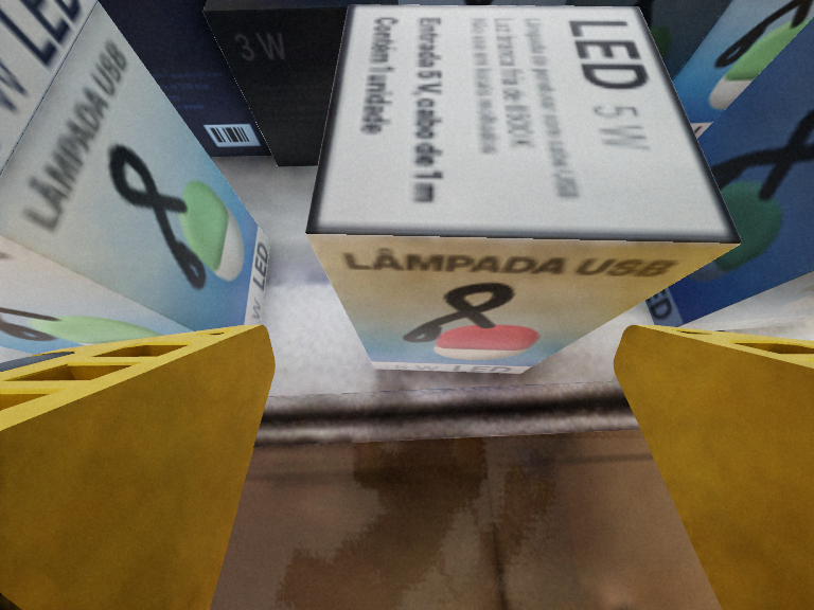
| the led bulb box at (439,250) breadth | 0.059m |
| physical length of the led bulb box at (439,250) | 0.095m |
